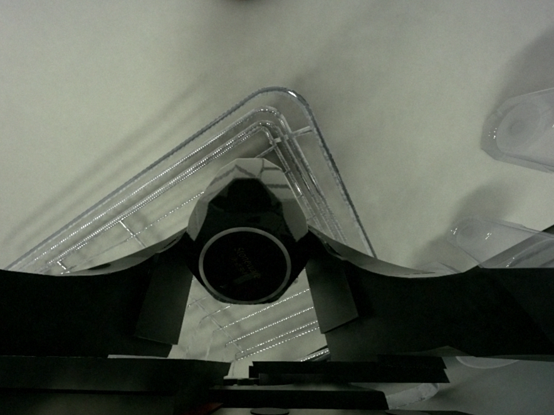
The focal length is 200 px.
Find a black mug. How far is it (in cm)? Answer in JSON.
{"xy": [244, 232], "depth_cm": 9.4}
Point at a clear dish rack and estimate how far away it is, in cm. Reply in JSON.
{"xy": [144, 201], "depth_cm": 18.6}
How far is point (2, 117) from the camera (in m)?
0.21
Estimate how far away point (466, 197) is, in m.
0.24
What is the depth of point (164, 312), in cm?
9.5
